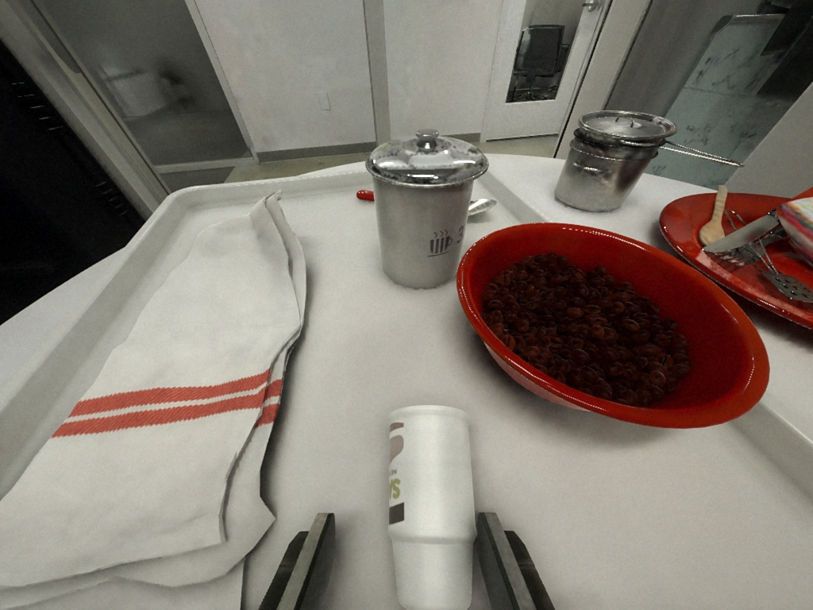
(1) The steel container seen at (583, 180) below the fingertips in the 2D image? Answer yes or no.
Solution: No.
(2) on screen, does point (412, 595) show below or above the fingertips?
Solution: Below.
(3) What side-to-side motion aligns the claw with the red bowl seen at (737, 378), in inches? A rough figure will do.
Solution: Right 6 in.
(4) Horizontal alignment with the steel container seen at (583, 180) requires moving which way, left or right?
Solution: Right.
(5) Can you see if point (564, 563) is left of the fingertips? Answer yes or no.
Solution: No.
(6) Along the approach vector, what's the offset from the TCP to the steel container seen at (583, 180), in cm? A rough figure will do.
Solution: Approximately 23 cm.
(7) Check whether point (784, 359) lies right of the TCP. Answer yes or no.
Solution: Yes.
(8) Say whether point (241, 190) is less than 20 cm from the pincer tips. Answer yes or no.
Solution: No.
